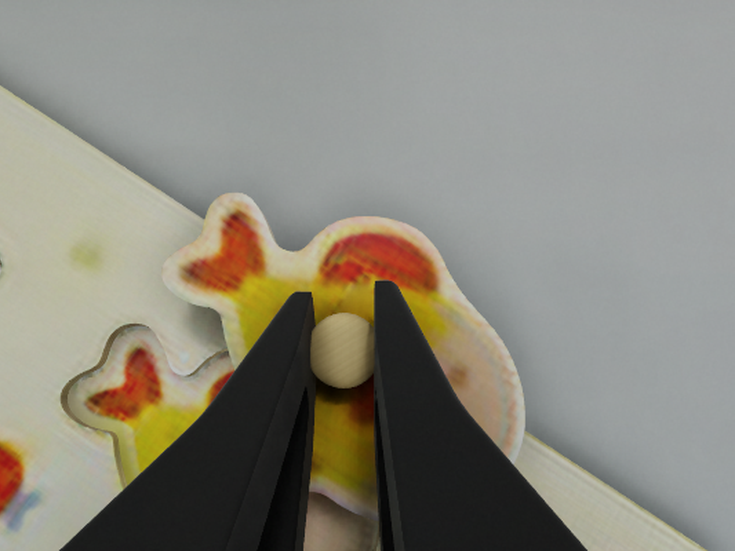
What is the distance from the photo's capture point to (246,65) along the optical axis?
0.474ft

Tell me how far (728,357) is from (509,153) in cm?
7.4

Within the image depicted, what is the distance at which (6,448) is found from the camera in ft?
0.366

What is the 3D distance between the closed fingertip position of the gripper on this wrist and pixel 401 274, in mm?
14

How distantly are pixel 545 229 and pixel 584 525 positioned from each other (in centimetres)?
6.9

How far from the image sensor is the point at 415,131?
0.477 feet

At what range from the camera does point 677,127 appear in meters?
0.154

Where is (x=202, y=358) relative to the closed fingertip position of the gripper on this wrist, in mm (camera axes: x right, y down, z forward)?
(-31, 11, 26)

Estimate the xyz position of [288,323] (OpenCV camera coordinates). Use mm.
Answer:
(-11, 7, 79)

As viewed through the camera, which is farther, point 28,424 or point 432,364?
point 28,424

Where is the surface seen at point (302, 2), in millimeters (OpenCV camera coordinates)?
(-17, -73, 151)

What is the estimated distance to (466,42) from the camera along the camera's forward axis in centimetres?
15.3

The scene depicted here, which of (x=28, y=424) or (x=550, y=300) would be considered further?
(x=550, y=300)

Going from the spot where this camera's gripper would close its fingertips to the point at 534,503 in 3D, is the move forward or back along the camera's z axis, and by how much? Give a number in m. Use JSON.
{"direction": "back", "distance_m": 0.050}

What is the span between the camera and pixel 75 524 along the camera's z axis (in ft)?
0.360

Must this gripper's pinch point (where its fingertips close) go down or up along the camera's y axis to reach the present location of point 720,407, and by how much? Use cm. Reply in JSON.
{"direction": "down", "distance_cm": 2.5}

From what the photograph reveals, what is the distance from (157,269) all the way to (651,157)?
128 mm

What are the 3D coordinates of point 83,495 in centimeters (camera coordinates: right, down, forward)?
(-5.5, 4.3, 11.1)

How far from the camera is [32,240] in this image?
12.2 cm

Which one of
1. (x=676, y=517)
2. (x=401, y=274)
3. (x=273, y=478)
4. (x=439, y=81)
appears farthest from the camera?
(x=439, y=81)

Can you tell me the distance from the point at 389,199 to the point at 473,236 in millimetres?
23

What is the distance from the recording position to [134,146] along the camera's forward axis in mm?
136

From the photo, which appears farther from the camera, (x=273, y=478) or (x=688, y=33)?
(x=688, y=33)

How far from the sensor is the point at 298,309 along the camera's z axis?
83 mm

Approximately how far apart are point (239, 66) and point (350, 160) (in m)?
0.038

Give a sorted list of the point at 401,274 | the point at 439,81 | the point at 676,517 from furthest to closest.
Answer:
the point at 439,81 > the point at 676,517 > the point at 401,274

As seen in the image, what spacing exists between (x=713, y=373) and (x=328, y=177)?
106 mm
